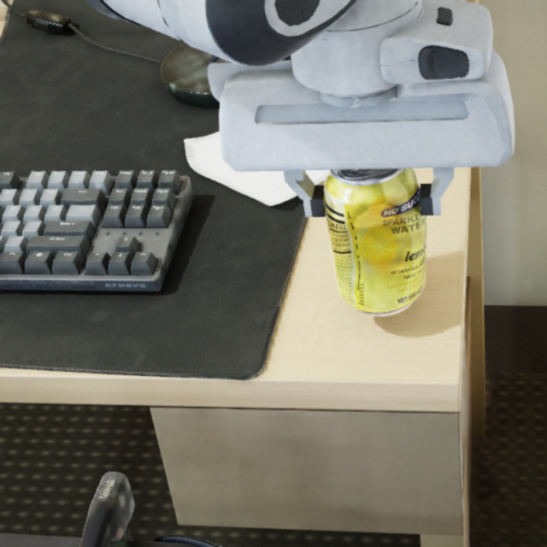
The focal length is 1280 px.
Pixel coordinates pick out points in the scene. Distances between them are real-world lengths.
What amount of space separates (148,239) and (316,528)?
0.897 ft

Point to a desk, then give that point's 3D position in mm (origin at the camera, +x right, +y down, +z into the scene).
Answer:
(360, 480), at (68, 161, 996)

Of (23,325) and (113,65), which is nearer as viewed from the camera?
(23,325)

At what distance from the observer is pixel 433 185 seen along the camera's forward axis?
0.898 meters

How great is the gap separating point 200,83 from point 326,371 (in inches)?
16.28

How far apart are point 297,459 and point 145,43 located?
0.564 meters

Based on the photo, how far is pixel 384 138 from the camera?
0.859m

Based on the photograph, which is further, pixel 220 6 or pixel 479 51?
pixel 479 51

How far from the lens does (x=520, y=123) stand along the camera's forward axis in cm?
175.7

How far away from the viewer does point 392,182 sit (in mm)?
879

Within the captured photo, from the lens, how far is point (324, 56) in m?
0.801

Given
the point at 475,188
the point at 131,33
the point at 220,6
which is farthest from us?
the point at 475,188

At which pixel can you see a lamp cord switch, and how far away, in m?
(61, 22), 1.389 m

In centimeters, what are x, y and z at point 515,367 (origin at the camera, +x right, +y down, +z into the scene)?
(38.5, 14.9, 202.8)

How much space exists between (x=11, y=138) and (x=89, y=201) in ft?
0.657

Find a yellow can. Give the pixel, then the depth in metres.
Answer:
[367, 224], 0.899 metres

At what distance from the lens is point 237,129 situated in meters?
0.873

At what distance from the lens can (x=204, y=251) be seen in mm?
1066

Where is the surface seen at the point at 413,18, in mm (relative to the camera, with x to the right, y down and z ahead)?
(88, -160, 801)

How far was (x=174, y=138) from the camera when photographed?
3.970 feet
